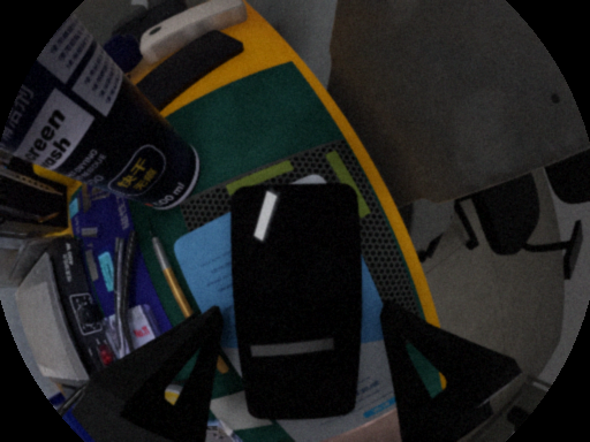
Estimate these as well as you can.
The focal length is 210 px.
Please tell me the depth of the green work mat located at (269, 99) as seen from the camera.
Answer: 16.9 centimetres
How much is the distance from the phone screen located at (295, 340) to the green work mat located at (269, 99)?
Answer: 19.1 centimetres
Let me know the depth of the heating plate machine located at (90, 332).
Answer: 11.6 centimetres
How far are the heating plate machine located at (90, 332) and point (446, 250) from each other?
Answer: 126.0 centimetres
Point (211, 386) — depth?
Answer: 7.6 centimetres
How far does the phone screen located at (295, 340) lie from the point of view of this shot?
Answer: 11.0 centimetres
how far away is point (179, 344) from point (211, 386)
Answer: 4.0 centimetres
